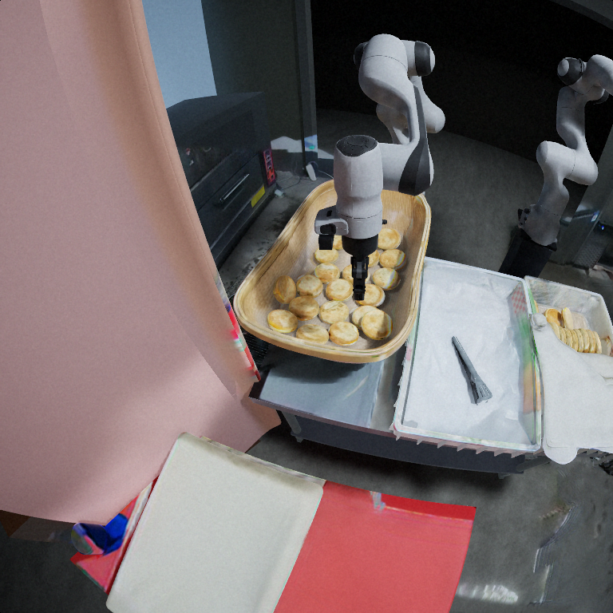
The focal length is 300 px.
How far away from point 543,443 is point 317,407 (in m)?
0.628

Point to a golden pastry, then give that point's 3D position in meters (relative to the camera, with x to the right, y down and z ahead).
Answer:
(344, 290), at (0.126, -0.052, 0.986)

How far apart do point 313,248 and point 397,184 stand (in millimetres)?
666

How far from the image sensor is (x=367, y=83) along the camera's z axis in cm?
50.2

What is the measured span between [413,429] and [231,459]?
0.460 m

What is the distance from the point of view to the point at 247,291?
82.7 cm

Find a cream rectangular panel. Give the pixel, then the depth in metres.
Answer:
(249, 513), 0.594 metres

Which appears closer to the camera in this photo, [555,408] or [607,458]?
[555,408]

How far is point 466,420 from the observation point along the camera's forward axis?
0.696m

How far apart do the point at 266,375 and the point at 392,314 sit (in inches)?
17.31

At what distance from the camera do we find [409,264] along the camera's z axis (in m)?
1.024

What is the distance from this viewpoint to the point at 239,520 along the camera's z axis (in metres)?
0.583

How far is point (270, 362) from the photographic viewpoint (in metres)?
0.892

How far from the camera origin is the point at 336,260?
43.47 inches

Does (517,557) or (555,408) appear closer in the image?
(555,408)

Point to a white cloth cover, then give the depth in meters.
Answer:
[572, 403], 0.572 meters

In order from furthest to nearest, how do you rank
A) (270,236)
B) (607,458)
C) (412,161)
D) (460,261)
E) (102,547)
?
(270,236) > (460,261) > (607,458) > (102,547) > (412,161)

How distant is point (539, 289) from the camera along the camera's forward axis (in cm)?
85.5

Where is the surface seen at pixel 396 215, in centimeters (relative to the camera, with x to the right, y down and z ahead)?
(35.4, -36.0, 110.1)

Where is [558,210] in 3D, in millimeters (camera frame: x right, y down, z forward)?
(904, -345, 762)
